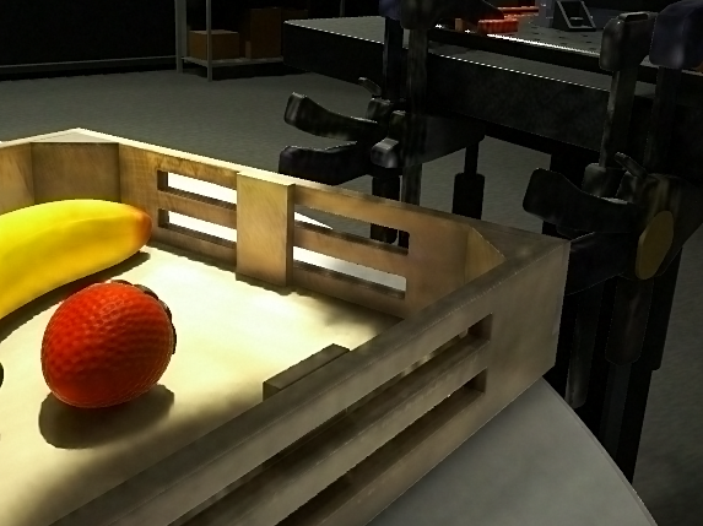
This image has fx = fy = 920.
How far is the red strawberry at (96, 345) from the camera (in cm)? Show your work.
True size ≈ 4.5 cm
Edge pixels: (40, 360), (173, 326)
Size in the image = √((173 − 40)² + (360 − 326)²) = 137 px
Distance from the camera = focal length × true size / size in the image = 920 × 4.5 / 137 = 30.2 cm
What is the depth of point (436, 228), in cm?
37.0
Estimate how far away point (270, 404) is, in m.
0.22
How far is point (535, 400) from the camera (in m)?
0.34
